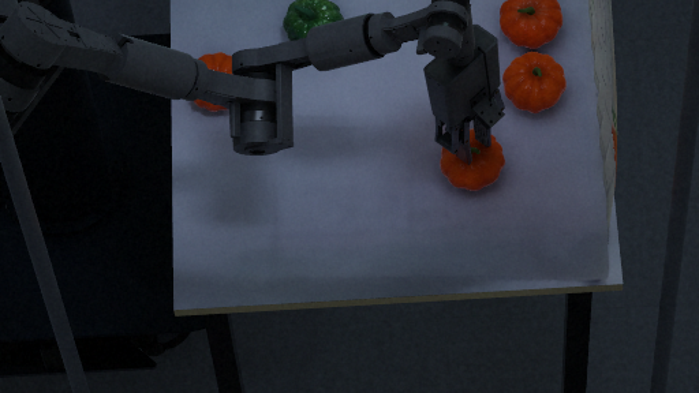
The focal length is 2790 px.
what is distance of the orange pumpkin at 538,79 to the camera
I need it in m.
About 3.72 m
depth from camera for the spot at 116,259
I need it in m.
About 4.23 m
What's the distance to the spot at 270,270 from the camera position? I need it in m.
About 3.66 m
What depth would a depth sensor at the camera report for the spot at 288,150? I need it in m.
About 3.75 m
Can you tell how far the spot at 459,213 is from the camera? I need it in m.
About 3.69 m
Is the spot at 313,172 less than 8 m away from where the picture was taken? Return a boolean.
True
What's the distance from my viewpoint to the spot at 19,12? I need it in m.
About 3.23 m
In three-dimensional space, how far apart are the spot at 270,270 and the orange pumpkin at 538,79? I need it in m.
About 0.44 m
